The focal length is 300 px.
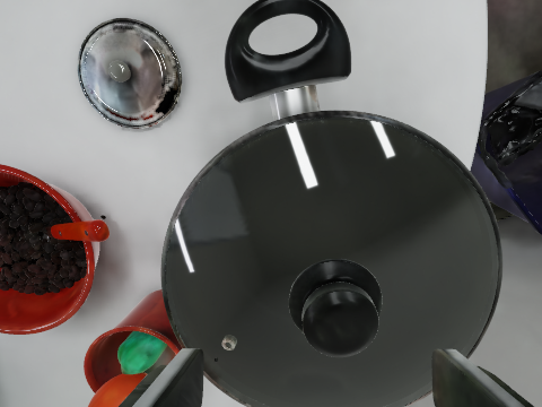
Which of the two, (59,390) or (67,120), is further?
(59,390)

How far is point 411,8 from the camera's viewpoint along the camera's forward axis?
26.2 cm

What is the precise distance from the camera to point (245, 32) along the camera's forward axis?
180mm

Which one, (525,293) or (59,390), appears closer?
(59,390)

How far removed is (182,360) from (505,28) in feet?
4.177

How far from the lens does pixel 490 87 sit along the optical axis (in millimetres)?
930

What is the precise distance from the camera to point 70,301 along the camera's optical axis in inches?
12.26

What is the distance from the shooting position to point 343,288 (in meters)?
0.164

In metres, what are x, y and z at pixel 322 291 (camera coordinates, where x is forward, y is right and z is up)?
(0.168, 0.031, -0.050)

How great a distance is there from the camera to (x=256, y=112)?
0.968 feet

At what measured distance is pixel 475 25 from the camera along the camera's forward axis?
0.260 meters

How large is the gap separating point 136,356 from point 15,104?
26.9 cm

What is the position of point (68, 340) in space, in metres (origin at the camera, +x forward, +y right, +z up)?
(0.372, -0.236, -0.162)

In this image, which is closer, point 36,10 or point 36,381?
point 36,10

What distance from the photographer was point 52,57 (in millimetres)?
301

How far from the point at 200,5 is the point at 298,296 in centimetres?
27.1

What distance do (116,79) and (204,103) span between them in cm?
7.6
